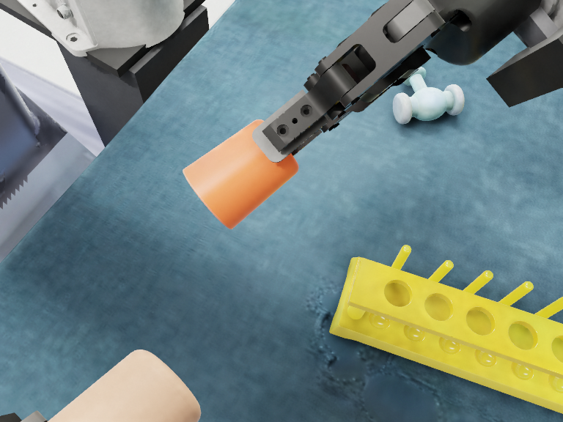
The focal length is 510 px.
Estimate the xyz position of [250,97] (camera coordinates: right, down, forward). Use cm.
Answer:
(-3.6, -13.2, 58.4)

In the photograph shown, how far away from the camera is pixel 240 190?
28.0 cm

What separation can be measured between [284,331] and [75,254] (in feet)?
0.696

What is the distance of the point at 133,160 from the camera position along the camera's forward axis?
0.536 meters

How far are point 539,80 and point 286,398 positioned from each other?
0.309 m

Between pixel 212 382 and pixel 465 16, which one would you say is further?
pixel 212 382

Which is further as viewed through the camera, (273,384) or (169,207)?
(169,207)

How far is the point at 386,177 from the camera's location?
53.9 cm

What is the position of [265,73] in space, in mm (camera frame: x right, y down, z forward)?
(-19, -164, 602)

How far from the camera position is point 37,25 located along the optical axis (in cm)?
61.4

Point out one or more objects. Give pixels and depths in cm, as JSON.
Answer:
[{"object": "yellow test tube rack", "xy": [475, 336], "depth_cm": 37.3}, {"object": "toy hammer", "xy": [431, 103], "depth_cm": 55.0}]

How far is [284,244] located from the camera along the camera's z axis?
0.498 metres

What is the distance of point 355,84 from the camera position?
24.6cm

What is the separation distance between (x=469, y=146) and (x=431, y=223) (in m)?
0.112

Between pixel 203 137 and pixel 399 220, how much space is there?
229 mm

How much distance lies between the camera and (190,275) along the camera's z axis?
479 millimetres

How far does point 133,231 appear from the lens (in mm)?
497
